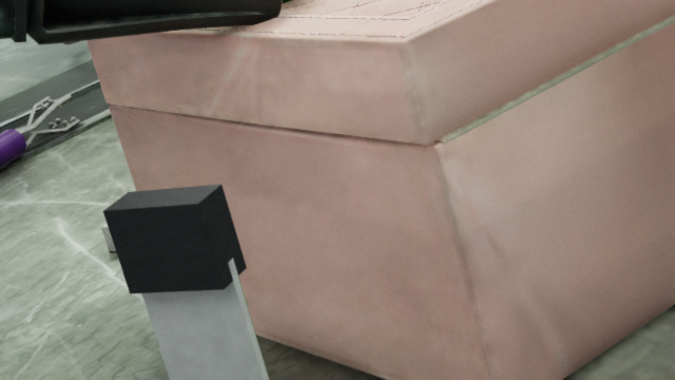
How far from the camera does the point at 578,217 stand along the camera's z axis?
413mm

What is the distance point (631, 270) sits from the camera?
1.406 ft

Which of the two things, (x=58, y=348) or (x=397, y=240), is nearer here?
(x=397, y=240)

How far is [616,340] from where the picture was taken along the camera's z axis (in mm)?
428

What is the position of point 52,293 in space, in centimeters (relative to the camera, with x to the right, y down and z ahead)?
(-11.2, 4.1, 58.8)

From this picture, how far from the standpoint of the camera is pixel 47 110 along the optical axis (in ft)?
2.63

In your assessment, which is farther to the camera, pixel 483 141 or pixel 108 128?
pixel 108 128

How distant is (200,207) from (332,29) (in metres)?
0.10

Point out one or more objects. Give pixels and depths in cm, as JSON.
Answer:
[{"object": "grey rectangular plate", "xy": [178, 255], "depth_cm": 33.4}]

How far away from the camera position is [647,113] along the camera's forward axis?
1.393 ft

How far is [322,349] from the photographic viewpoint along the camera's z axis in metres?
0.47

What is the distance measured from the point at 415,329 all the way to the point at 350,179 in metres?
0.05

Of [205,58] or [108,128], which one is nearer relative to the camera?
[205,58]

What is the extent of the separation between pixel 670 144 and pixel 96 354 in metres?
0.21

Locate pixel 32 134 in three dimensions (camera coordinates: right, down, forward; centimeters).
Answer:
(-16.2, -2.9, 79.5)

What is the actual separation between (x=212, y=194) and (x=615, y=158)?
137mm

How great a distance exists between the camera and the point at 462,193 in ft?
1.26

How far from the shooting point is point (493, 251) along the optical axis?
395 millimetres
